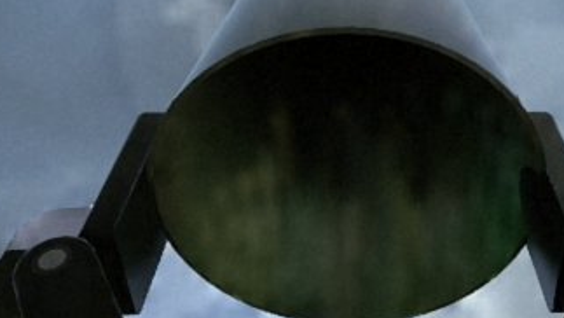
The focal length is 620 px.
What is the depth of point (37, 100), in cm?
22.7
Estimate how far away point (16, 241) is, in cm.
10.3
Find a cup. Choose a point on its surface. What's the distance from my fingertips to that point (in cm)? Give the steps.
Where the fingertips would meet: at (346, 121), depth ≈ 14.5 cm
Cup: at (288, 205), depth ≈ 16.1 cm
Forward = object depth - fingertip depth = 16.1 - 14.5 = 1.6 cm
Right of the fingertips ≈ -1.5 cm
Down from the fingertips ≈ 2.3 cm
Total distance = √(forward² + right² + down²) = √(1.6² + (-1.5)² + 2.3²) = 3.2 cm
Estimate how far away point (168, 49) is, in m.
0.216
